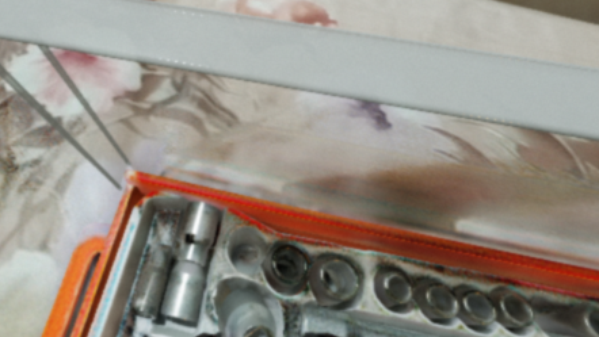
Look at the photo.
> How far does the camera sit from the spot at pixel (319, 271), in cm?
12.1 cm.
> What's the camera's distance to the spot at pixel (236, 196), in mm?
119 mm.
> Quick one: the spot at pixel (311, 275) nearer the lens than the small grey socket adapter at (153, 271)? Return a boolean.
False
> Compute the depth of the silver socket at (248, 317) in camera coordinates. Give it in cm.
10.9 cm.
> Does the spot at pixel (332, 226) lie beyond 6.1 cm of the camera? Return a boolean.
True
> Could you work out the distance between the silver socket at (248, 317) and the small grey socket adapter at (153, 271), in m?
0.036 m.
